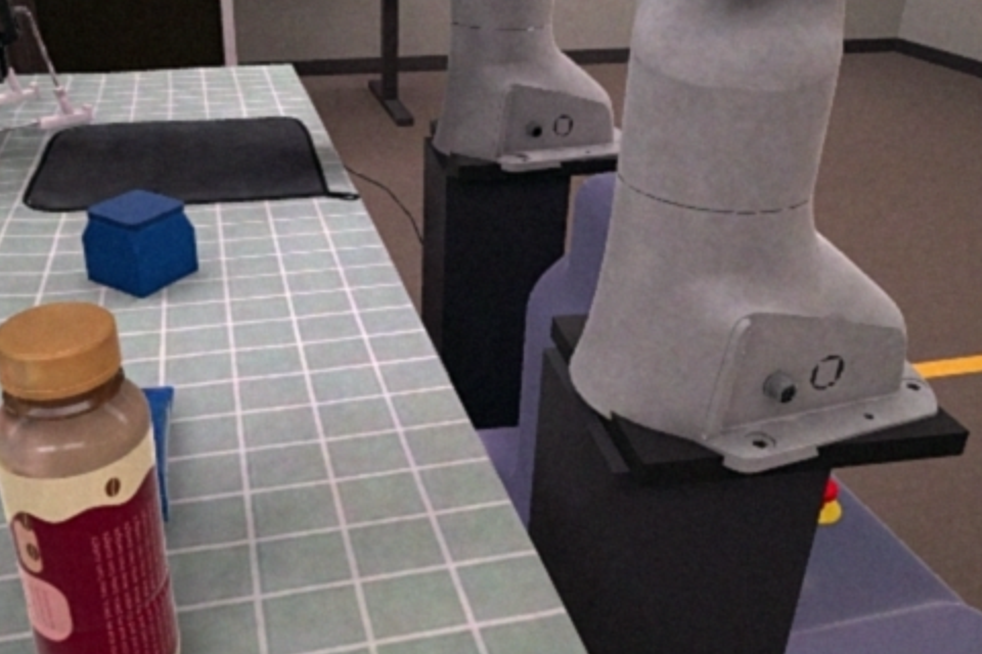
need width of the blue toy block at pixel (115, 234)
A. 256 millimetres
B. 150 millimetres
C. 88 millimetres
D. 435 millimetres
C

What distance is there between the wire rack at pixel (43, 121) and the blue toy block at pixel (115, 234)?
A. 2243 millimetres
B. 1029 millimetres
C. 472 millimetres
C

